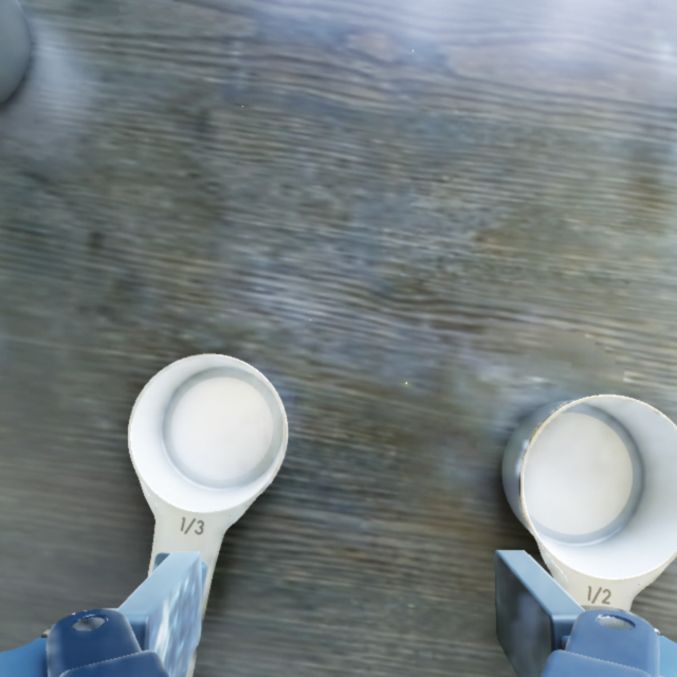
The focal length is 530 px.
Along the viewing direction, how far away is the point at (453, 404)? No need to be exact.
0.25 m
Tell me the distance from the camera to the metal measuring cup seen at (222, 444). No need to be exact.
0.24 m
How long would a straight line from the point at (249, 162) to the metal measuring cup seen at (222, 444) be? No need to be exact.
0.13 m
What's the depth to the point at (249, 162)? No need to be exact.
0.26 m
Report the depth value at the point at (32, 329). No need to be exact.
0.25 m
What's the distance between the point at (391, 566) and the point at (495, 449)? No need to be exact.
0.07 m
